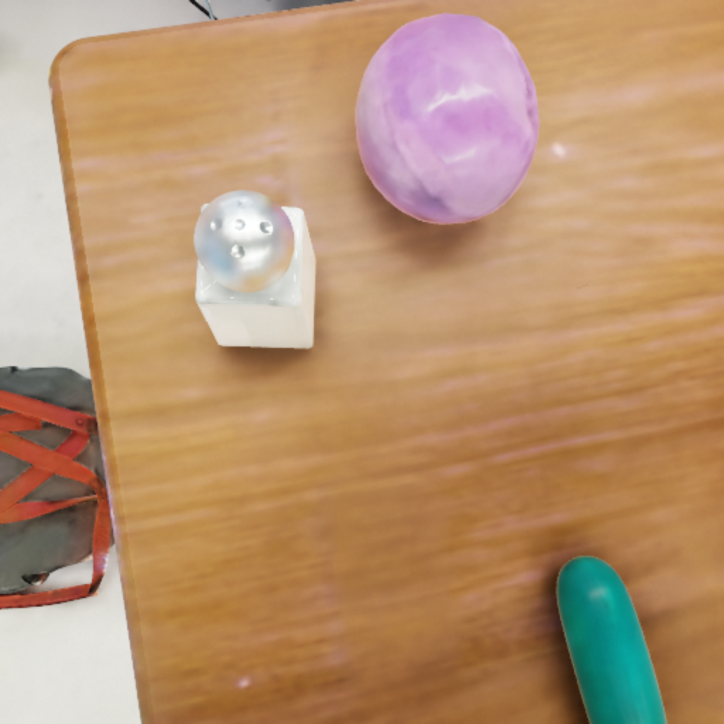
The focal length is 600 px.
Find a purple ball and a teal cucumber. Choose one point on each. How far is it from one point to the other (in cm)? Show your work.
Purple ball: at (465, 160), depth: about 18.2 cm
Teal cucumber: at (587, 586), depth: about 20.1 cm
Difference across the image: about 14.3 cm
Depth difference = 20.1 - 18.2 = 1.9 cm
Straight-line distance = sqrt(difference across the image^2 + depth difference^2) = sqrt(14.3^2 + 1.9^2) = 14.4 cm
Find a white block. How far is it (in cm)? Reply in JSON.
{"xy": [234, 273], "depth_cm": 14.8}
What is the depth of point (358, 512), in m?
0.22
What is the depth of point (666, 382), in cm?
23.1
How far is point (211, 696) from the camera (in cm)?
20.5
